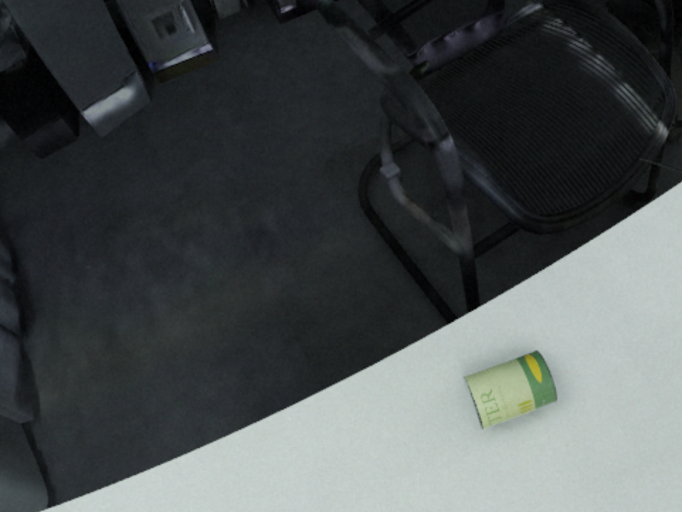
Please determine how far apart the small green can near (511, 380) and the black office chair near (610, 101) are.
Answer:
It comes to 745 millimeters.
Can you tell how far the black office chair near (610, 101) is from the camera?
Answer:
892 millimeters or so.
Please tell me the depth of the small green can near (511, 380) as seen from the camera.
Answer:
Around 375 millimeters.
